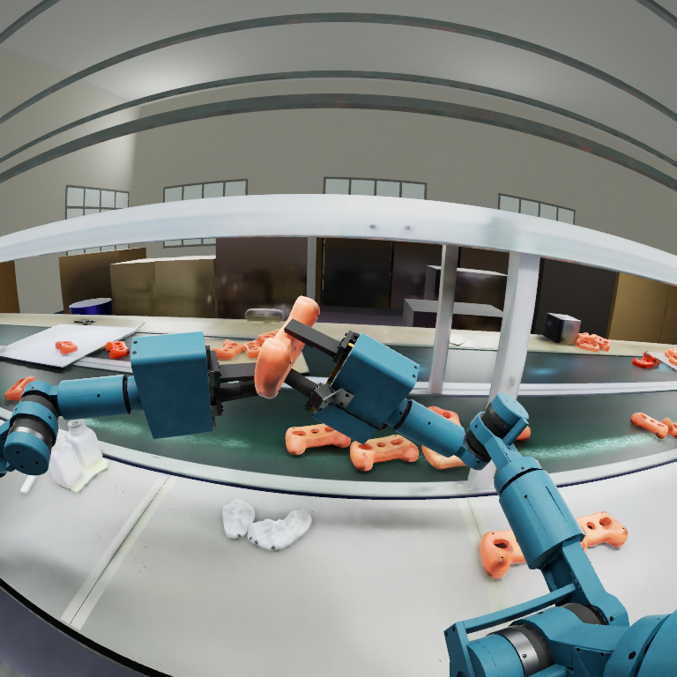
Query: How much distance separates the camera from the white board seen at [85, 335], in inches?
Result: Roughly 52.3 inches
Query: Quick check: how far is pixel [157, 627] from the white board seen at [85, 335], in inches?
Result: Roughly 60.3 inches
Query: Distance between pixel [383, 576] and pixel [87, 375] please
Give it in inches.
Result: Roughly 45.0 inches
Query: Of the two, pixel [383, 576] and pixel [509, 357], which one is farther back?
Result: Pixel [509, 357]
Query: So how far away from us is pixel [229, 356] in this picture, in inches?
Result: Roughly 45.4 inches
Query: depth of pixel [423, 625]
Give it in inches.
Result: Roughly 12.0 inches
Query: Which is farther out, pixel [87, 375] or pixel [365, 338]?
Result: Pixel [87, 375]
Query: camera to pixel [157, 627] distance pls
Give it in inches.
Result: Roughly 10.4 inches
